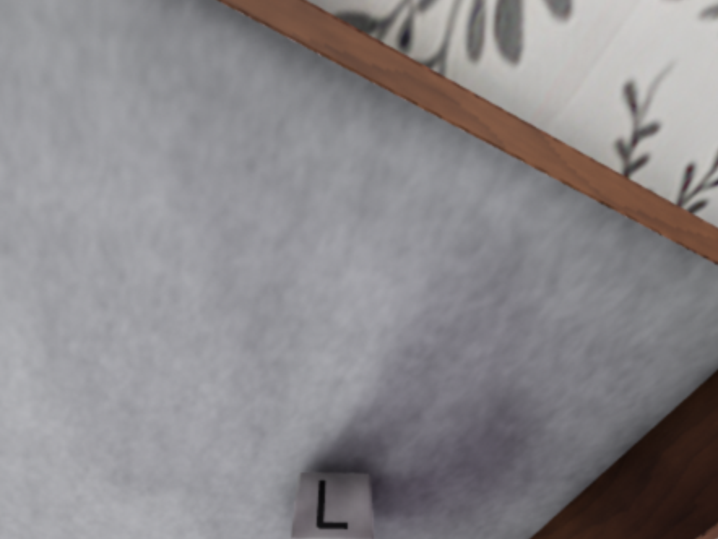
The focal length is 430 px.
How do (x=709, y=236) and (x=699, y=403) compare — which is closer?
(x=709, y=236)

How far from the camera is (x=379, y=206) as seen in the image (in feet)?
0.273

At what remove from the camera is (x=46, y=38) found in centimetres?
7.0

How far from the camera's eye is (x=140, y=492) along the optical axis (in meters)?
0.114

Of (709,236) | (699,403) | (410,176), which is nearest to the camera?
(709,236)

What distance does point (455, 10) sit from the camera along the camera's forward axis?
7.7cm

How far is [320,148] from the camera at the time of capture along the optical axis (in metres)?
0.079

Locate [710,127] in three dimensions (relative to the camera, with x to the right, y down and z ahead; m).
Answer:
(0.066, -0.026, 0.086)

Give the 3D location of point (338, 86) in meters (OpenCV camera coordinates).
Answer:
(-0.004, -0.030, 0.075)

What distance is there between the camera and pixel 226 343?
95mm

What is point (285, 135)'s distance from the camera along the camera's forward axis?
0.077 meters

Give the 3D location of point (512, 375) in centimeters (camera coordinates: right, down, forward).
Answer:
(3.6, 2.6, 10.1)

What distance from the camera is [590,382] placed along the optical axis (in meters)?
0.102

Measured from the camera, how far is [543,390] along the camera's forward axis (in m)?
0.103

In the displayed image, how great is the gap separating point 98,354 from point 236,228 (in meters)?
0.047

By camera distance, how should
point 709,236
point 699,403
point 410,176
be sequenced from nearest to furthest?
point 709,236 → point 410,176 → point 699,403

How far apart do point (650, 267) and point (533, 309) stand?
0.079ft

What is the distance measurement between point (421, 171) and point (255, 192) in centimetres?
3.1

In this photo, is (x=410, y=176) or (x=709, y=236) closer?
(x=709, y=236)

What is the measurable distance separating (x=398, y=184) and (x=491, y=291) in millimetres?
31
